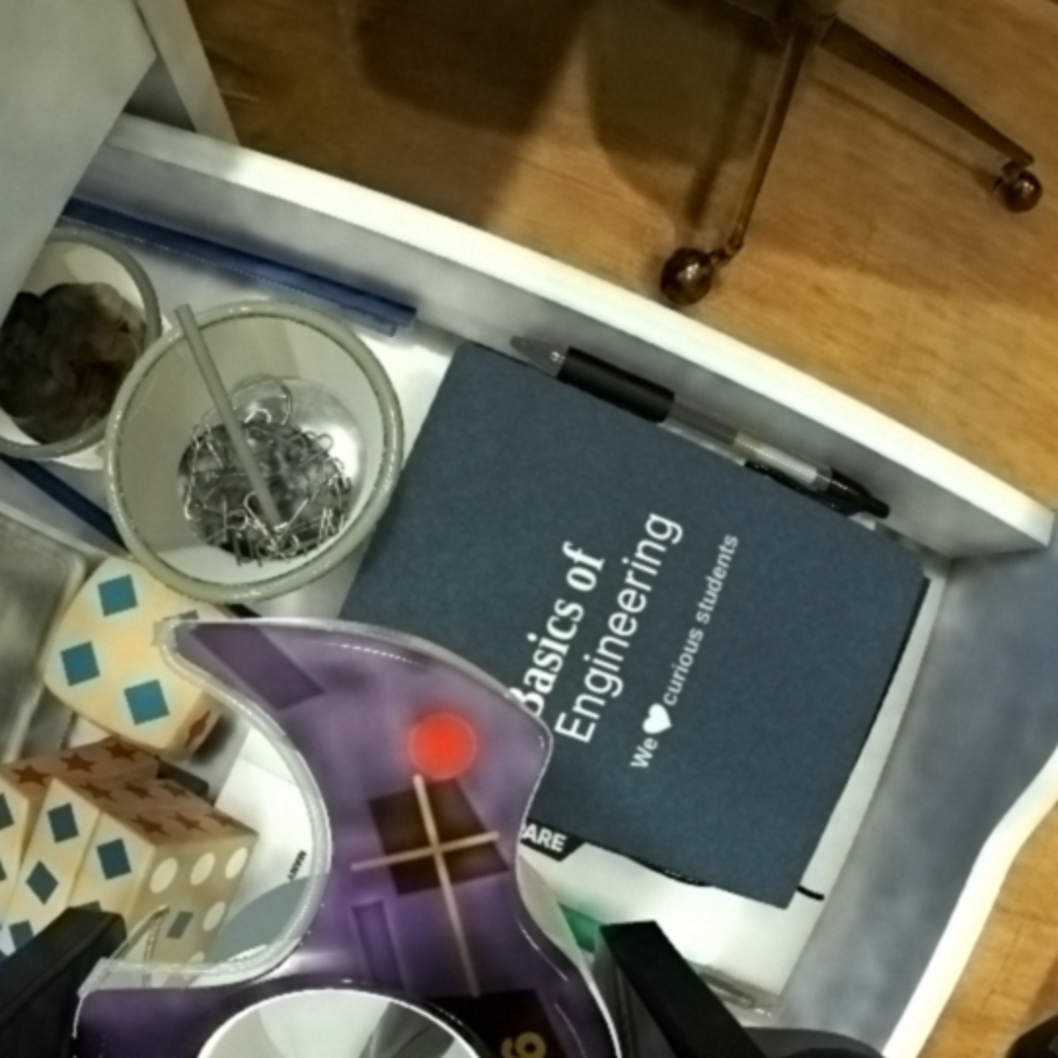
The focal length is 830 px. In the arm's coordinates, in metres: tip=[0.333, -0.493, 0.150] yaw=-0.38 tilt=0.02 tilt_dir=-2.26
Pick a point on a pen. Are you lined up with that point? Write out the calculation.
Pen: at (548, 353)
Going straight down, the gripper lands at: (397, 762)
Error right in the image ≈ 0.047 m
Error up in the image ≈ 0.124 m
Image right, in the arm's axes = (cos(yaw), sin(yaw)) = (cos(-0.38), sin(-0.38)) = (0.929, -0.371)
Image up, in the arm's axes = (-sin(yaw), cos(yaw)) = (0.371, 0.929)
Move = error right × image right + error up × image up = 0.047 × (0.929, -0.371) + 0.124 × (0.371, 0.929) = (0.090, 0.098) m
Goal = tip + move = (0.333, -0.493) + (0.090, 0.098) = (0.423, -0.395) m
Length of the move = √(0.090² + 0.098²) = 0.133 m
Lined up (within 0.02 m)? 0.133 ≥ 0.02, so no
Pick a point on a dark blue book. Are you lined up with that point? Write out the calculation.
Dark blue book: at (727, 768)
Going straight down, the gripper lands at: (397, 762)
Error right in the image ≈ 0.105 m
Error up in the image ≈ -0.007 m
Image right, in the arm's axes = (cos(yaw), sin(yaw)) = (cos(-0.38), sin(-0.38)) = (0.929, -0.371)
Image up, in the arm's axes = (-sin(yaw), cos(yaw)) = (0.371, 0.929)
Move = error right × image right + error up × image up = 0.105 × (0.929, -0.371) + (-0.007) × (0.371, 0.929) = (0.095, -0.045) m
Goal = tip + move = (0.333, -0.493) + (0.095, -0.045) = (0.428, -0.538) m
Length of the move = √(0.095² + (-0.045)²) = 0.105 m
Lined up (within 0.02 m)? 0.105 ≥ 0.02, so no
